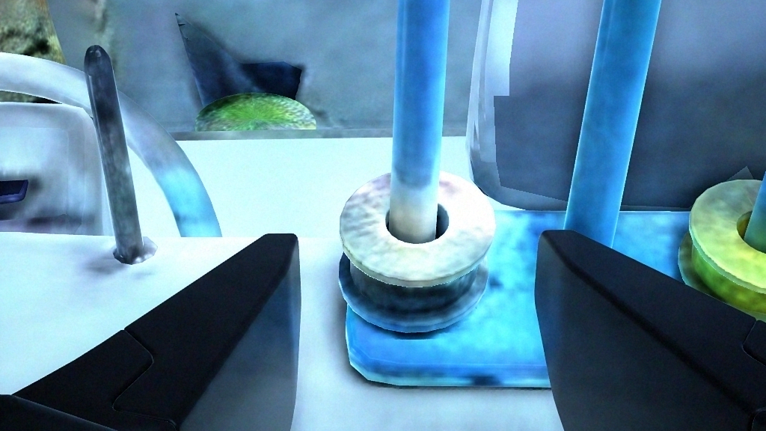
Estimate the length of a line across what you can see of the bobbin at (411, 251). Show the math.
Physical span ≈ 2.0 cm
Opposite edges: (343, 251), (488, 251)
Apparent span = 488 - 343 = 145 px
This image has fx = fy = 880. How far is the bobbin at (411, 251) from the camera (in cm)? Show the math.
Distance from the camera = focal length * physical span / apparent span = 880 * 2.0 / 145 = 12.1 cm
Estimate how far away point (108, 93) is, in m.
0.129
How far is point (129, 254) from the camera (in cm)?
14.7
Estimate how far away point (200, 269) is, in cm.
14.6
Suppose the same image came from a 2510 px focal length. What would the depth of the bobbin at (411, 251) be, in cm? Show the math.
Distance from the camera = focal length * physical span / apparent span = 2510 * 2.0 / 145 = 34.6 cm
